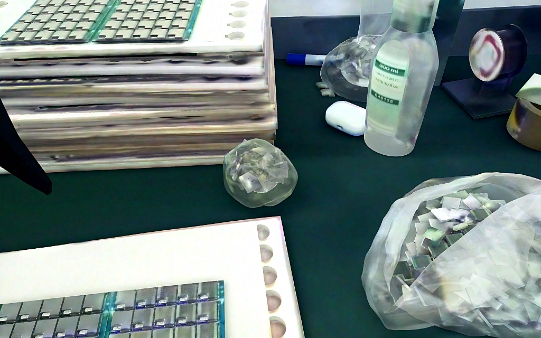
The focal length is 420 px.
[INFO] the surface at (307, 264) to the surface at (403, 25) dist: 27.2 centimetres
[INFO] the white tray located at (278, 274) to the surface at (50, 143) dist: 34.5 centimetres
[INFO] the surface at (344, 253) to the clear bottle located at (404, 69) dist: 21.3 centimetres
[INFO] the surface at (315, 281) to the surface at (230, 54) dist: 27.3 centimetres
[INFO] the clear bottle located at (404, 69) range from camera: 46.6 centimetres
